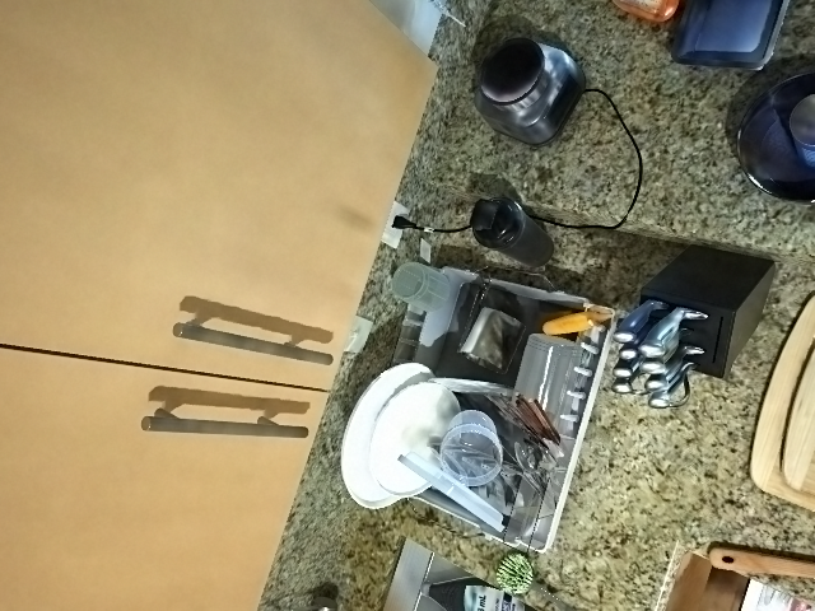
The object referred to as the glass is roughly 113 millimeters long.
To grasp the glass, the gripper must open about 76 millimeters.
The distance between the lens and the wooden spoon at (x=807, y=570) is 986 millimeters.
The camera sees the black knife block at (x=679, y=284) at a depth of 995 millimeters.
